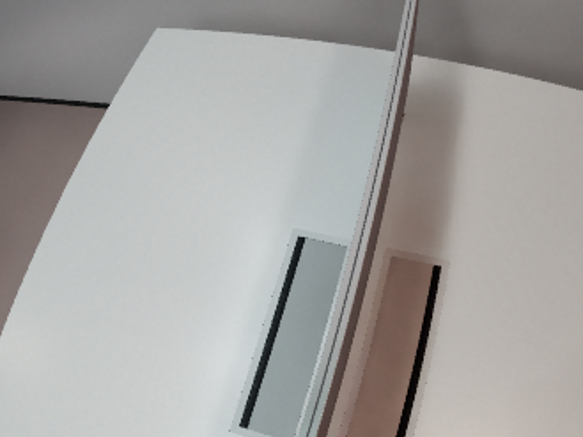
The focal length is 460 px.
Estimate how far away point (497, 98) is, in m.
0.973
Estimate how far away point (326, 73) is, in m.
1.062
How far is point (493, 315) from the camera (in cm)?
75.6
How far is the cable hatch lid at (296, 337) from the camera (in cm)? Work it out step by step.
Actual size ~ 7.8 cm
Edges: (278, 332), (320, 345)
Size in pixels = sqrt((320 - 278)**2 + (345 - 332)**2) = 44 px
Depth = focal length * actual size / size in pixels = 460 * 7.8 / 44 = 81.5 cm
